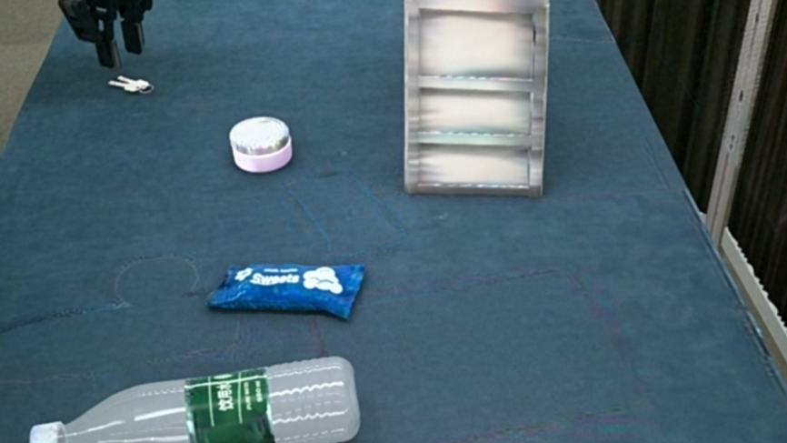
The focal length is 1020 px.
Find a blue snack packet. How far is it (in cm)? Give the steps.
Location: (328, 282)
Edges: (215, 289), (357, 291)
Size in the image = sqrt((357 - 215)**2 + (291 - 289)**2) = 142 px
True size ~ 12.5 cm
Depth = focal length * true size / size in the image = 1020 * 12.5 / 142 = 89.8 cm
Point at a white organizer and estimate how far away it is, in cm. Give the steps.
Location: (462, 136)
Edges: (404, 39), (548, 39)
Size in the image = 548 - 404 = 144 px
True size ~ 13.0 cm
Depth = focal length * true size / size in the image = 1020 * 13.0 / 144 = 92.1 cm
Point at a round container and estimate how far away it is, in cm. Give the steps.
Location: (244, 162)
Edges: (236, 162), (291, 152)
Size in the image = sqrt((291 - 236)**2 + (162 - 152)**2) = 56 px
True size ~ 5.8 cm
Depth = focal length * true size / size in the image = 1020 * 5.8 / 56 = 105.6 cm
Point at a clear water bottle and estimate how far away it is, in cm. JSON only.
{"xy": [179, 440], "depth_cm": 71.0}
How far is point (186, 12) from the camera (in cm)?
135.3
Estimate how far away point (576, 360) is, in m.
0.840
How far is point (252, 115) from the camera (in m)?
1.144
